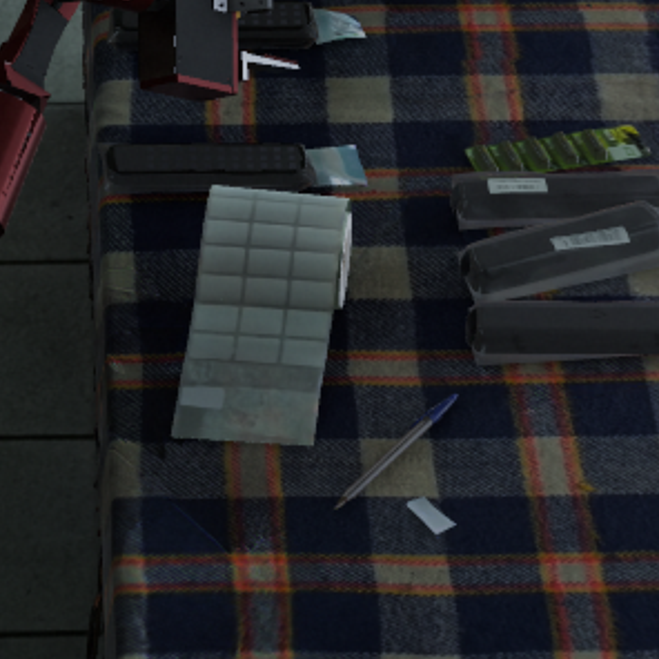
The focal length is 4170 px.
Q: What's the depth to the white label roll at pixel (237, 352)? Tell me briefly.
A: Approximately 10.6 feet.
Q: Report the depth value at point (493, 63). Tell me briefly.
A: I'd estimate 11.8 feet.
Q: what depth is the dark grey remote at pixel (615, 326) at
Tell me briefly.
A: Looks like 10.7 feet.
